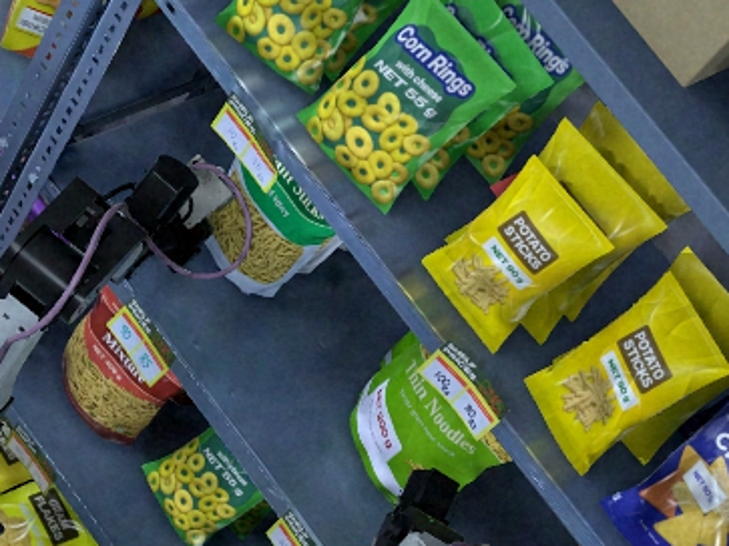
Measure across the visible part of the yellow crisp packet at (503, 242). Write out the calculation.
True size ≈ 10.5 cm
Endpoints: (479, 215), (546, 290)
Size in pixels = sqrt((546 - 479)^2 + (290 - 215)^2) = 101 px
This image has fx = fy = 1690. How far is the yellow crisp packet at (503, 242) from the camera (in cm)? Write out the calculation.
Depth = focal length * true size / size in pixels = 1690 * 10.5 / 101 = 175.7 cm
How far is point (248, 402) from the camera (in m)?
2.102
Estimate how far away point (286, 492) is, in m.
2.060
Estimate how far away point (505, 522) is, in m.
2.203
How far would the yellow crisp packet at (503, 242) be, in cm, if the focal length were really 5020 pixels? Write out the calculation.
Depth = focal length * true size / size in pixels = 5020 * 10.5 / 101 = 521.9 cm
